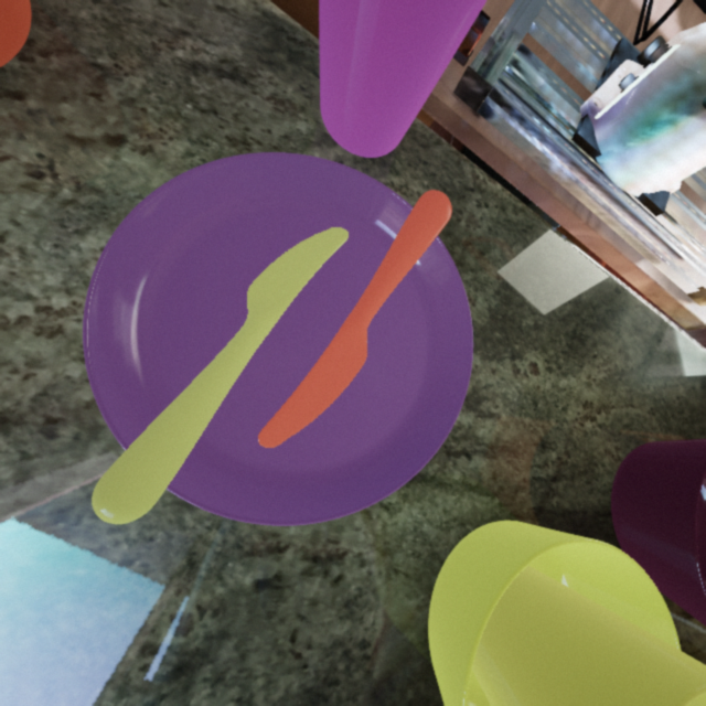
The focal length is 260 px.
Q: How far does the camera sit from pixel (x=631, y=175) (millimetres)? Tell me briefly.
A: In camera coordinates, pixel (x=631, y=175) has a depth of 342 mm.
Q: depth of the yellow-green knife at (x=149, y=459)
Measure in millimetres. Answer in a sentence.
A: As far as I can tell, the yellow-green knife at (x=149, y=459) is 99 mm from the camera.
Q: Tell me the distance from the viewpoint to the orange utensil at (x=338, y=372). Measure in millimetres. Tell me briefly.
A: The orange utensil at (x=338, y=372) sits 138 mm from the camera.
Q: How much distance separates the camera from pixel (x=653, y=190) (millimetres)? Tell me briefly.
A: The depth at pixel (x=653, y=190) is 358 mm.
